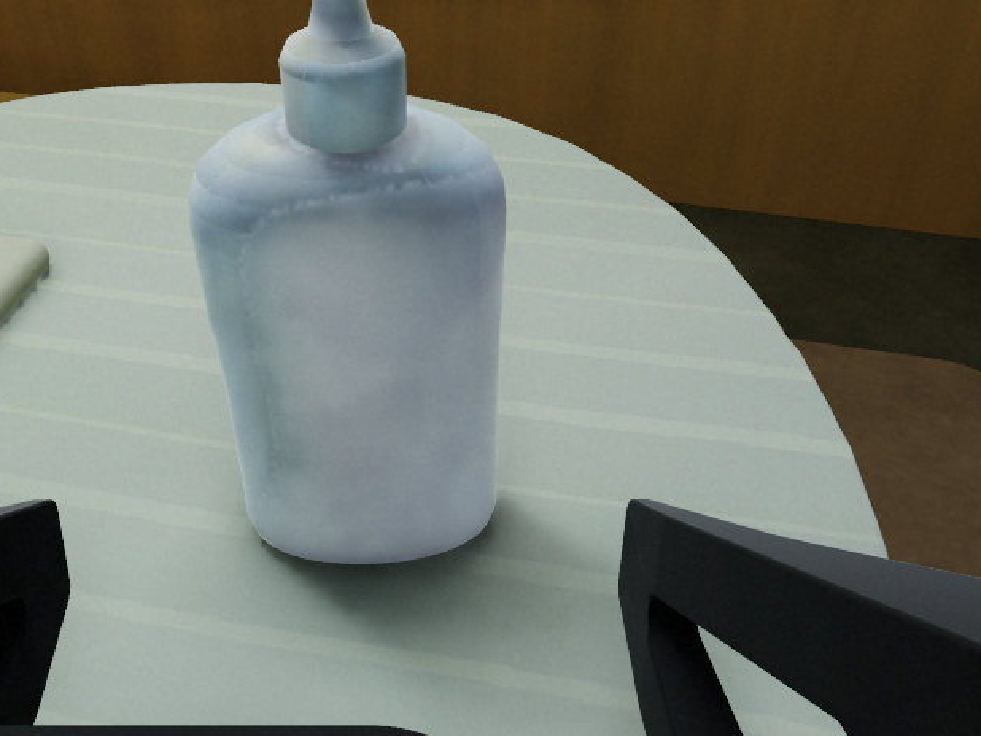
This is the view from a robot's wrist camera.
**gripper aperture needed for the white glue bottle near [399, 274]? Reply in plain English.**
It measures about 0.043m.

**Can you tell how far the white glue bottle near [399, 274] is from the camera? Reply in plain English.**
The camera is 0.135m from the white glue bottle near [399, 274].

